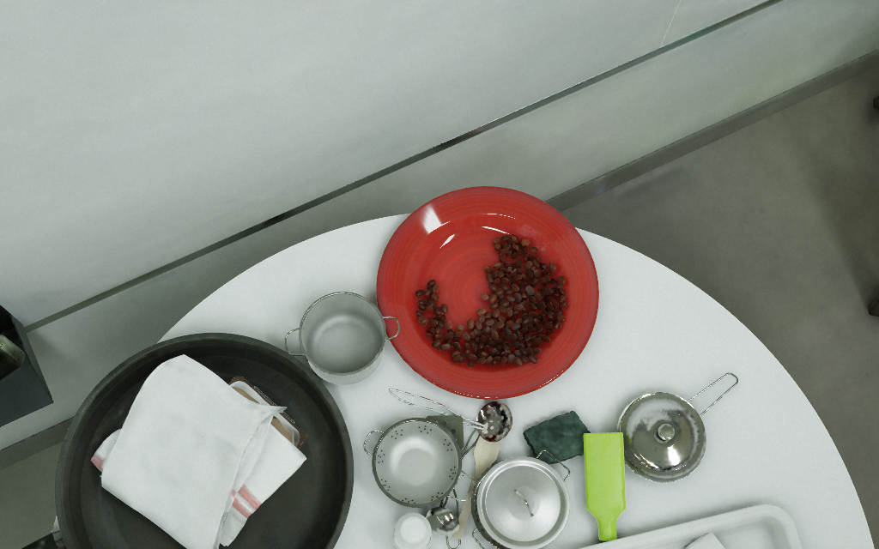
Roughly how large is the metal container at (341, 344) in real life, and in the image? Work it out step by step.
Actual size: about 10.1 cm
Edge pixels: (305, 311), (380, 363)
Size in pixels = sqrt((380 - 305)^2 + (363 - 311)^2) = 91 px
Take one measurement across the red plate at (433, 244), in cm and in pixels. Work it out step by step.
Actual size: about 25.8 cm
Edge pixels: (451, 191), (526, 394)
Size in pixels = sqrt((526 - 451)^2 + (394 - 191)^2) = 216 px
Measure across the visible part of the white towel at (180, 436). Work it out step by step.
Actual size: about 17.4 cm
Edge pixels: (133, 402), (266, 499)
Size in pixels = sqrt((266 - 133)^2 + (499 - 402)^2) = 165 px
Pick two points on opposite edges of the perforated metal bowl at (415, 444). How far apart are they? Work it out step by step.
Actual size: about 9.6 cm
Edge pixels: (376, 482), (460, 450)
Size in pixels = sqrt((460 - 376)^2 + (482 - 450)^2) = 90 px
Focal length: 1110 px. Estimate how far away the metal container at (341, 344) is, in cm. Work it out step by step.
Depth = focal length * actual size / size in pixels = 1110 * 10.1 / 91 = 123.2 cm
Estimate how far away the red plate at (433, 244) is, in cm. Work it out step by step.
Depth = focal length * actual size / size in pixels = 1110 * 25.8 / 216 = 132.6 cm
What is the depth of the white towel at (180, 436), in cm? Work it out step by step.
Depth = focal length * actual size / size in pixels = 1110 * 17.4 / 165 = 117.1 cm
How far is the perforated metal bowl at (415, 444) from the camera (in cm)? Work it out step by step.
Depth = focal length * actual size / size in pixels = 1110 * 9.6 / 90 = 118.4 cm
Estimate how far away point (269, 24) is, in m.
1.082
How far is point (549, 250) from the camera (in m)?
1.313
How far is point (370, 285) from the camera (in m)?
1.303
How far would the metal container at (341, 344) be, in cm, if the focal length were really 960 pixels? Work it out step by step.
Depth = focal length * actual size / size in pixels = 960 * 10.1 / 91 = 106.5 cm
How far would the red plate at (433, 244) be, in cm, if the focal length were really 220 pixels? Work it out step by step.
Depth = focal length * actual size / size in pixels = 220 * 25.8 / 216 = 26.3 cm
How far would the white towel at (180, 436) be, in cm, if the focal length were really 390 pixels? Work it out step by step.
Depth = focal length * actual size / size in pixels = 390 * 17.4 / 165 = 41.1 cm
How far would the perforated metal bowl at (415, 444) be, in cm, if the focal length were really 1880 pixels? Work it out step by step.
Depth = focal length * actual size / size in pixels = 1880 * 9.6 / 90 = 200.5 cm
